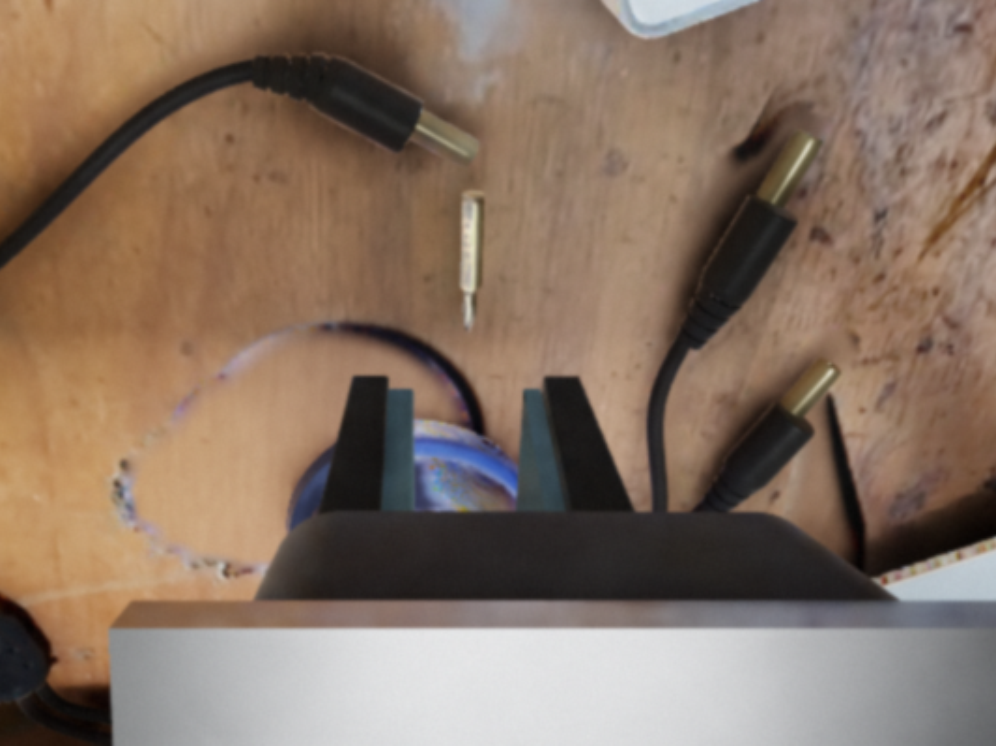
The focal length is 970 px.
What lateral and vertical jog brings the TCP onto the line toward the black power cable seen at (x=755, y=251), in cm?
Answer:
right 5.4, up 0.4
how should the end effector move to reach the spot at (x=894, y=509), relative to itself
[cm]
Answer:
right 10.0, down 6.2, forward 7.2
What's the camera depth reading for the spot at (x=950, y=382), in cm?
Answer:
19.7
distance left right from fingers to the spot at (x=950, y=382), in cm?
Answer:
right 10.3
What's the along-axis gap between the gripper tips and the black power cable seen at (x=755, y=251), in cm?
Answer:
6.2
How far in front of the end effector tip, along its axis, is the spot at (x=53, y=502), in cm?
Answer:
7.2
